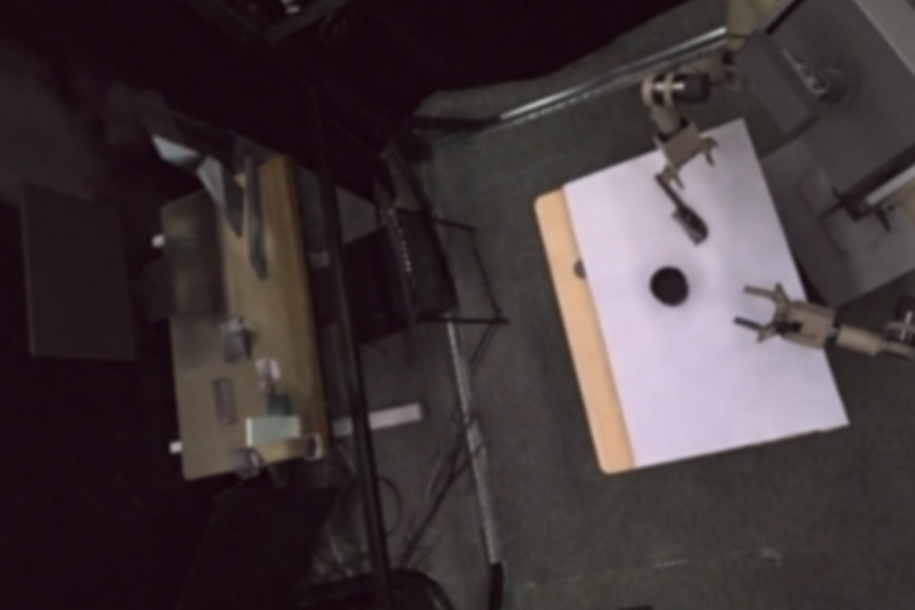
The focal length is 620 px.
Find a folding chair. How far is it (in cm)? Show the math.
Location: (393, 290)
Endpoints: (379, 174), (430, 322)
Size in pixels = sqrt((430 - 379)**2 + (322 - 174)**2) = 157 px
Real size ~ 50.6 cm
Depth = focal length * real size / size in pixels = 620 * 50.6 / 157 = 199.8 cm
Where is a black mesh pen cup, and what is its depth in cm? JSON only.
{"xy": [666, 291], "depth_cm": 161.6}
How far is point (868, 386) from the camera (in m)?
1.97
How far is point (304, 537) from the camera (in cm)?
248.0
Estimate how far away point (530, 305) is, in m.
2.43
